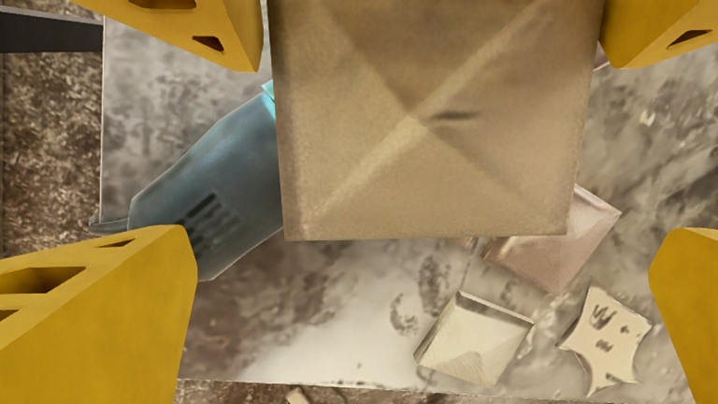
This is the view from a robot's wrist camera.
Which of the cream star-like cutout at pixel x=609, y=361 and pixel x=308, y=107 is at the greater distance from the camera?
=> The cream star-like cutout at pixel x=609, y=361
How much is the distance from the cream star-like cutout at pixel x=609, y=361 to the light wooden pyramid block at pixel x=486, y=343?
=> 123 millimeters
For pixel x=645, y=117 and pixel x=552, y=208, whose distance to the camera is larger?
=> Pixel x=645, y=117
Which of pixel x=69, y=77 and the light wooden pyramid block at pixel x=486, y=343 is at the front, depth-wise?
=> The light wooden pyramid block at pixel x=486, y=343
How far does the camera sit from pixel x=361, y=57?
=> 84 millimeters
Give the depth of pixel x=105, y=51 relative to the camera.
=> 211 millimeters
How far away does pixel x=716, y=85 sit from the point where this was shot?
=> 274 millimeters
